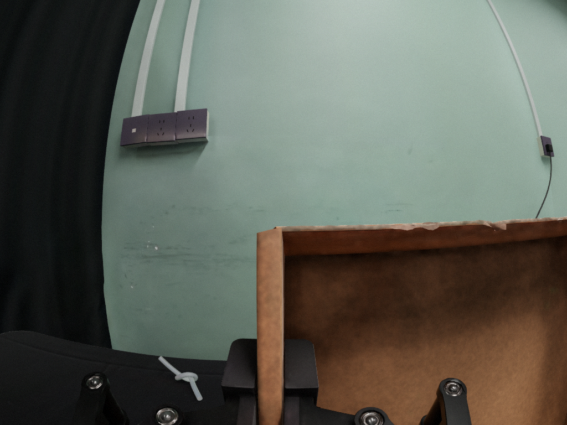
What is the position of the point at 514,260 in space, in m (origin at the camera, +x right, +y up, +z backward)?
(0.114, -0.024, -0.102)

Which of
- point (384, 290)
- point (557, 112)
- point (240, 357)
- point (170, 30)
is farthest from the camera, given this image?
point (557, 112)

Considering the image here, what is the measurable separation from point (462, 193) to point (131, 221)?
1.009 m

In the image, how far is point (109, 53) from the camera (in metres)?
0.644

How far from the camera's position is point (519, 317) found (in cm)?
9.5

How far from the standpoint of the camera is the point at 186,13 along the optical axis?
30.11 inches

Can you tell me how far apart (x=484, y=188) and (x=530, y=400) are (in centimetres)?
90.3

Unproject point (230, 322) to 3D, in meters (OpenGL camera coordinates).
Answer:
(-0.143, -0.295, -0.695)

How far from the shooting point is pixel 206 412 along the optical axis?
0.157 feet

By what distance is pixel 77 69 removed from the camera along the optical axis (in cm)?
58.5

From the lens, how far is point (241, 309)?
700mm

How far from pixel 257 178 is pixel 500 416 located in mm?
701

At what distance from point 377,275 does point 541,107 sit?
1.491 metres

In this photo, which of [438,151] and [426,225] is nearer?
[426,225]

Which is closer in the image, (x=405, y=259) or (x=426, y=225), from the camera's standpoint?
(x=426, y=225)

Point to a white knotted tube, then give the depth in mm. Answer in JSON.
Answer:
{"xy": [190, 377], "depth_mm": 317}

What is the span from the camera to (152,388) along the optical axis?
11.51 inches

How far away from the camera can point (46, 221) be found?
55.9 cm
